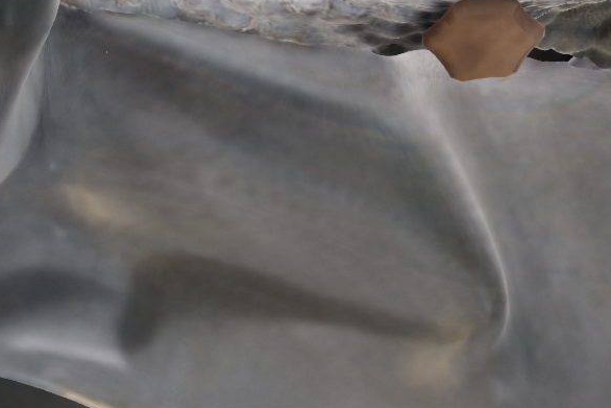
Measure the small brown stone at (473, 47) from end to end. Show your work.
True size ~ 1.9 cm
Edge pixels: (447, 72), (521, 4)
Size in the image = sqrt((521 - 447)**2 + (72 - 4)**2) = 100 px
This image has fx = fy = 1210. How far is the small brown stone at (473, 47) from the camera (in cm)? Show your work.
Distance from the camera = focal length * true size / size in the image = 1210 * 1.9 / 100 = 23.0 cm
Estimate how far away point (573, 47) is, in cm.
27.2
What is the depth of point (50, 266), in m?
0.29
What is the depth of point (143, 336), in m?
0.29
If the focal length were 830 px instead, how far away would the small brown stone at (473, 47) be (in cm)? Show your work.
Distance from the camera = focal length * true size / size in the image = 830 * 1.9 / 100 = 15.8 cm
